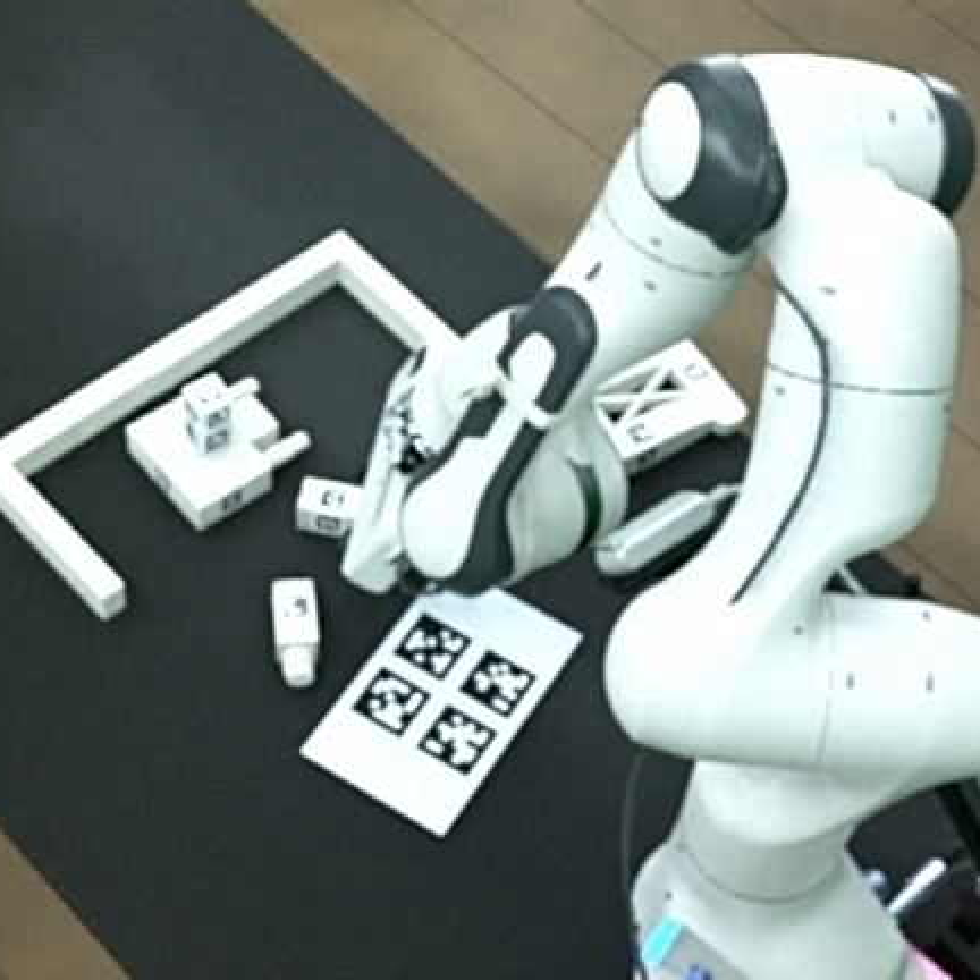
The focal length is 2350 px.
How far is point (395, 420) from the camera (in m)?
1.780
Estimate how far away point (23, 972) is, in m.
2.450
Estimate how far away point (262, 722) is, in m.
1.810
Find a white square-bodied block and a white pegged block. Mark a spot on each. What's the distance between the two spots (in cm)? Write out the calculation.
White square-bodied block: pixel (300, 609), depth: about 183.6 cm
White pegged block: pixel (232, 475), depth: about 190.2 cm
Difference across the image: about 12.2 cm
Depth difference = 190.2 - 183.6 = 6.6 cm
Total distance = sqrt(difference across the image^2 + depth difference^2) = sqrt(12.2^2 + 6.6^2) = 13.9 cm
